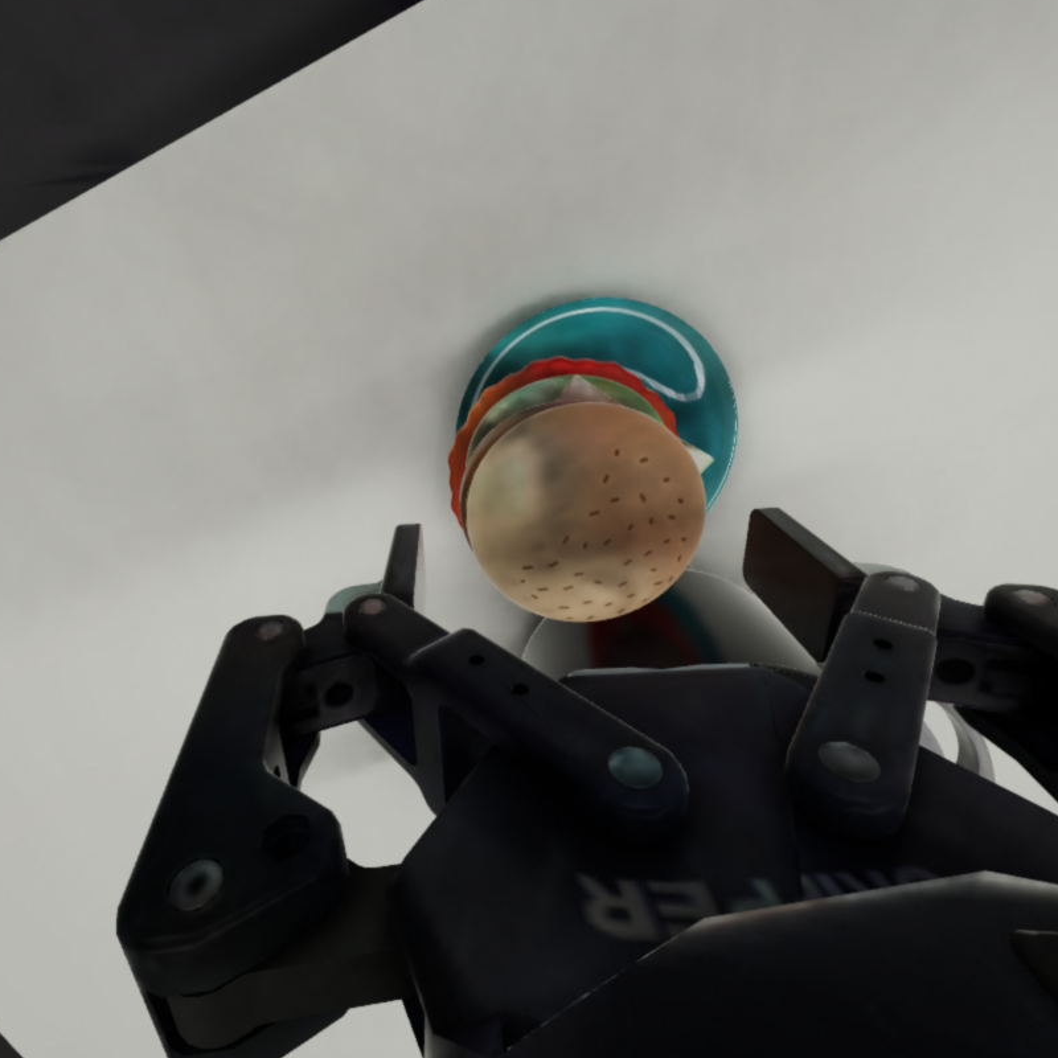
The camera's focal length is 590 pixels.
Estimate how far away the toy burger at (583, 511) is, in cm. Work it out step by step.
True span ≈ 6.5 cm
Opposite edges: (467, 511), (705, 511)
Apparent span = 705 - 467 = 238 px
Distance = focal length · true span / apparent span = 590 · 6.5 / 238 = 16.1 cm
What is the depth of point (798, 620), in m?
0.134
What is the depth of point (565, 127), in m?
0.192
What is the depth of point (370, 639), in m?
0.104
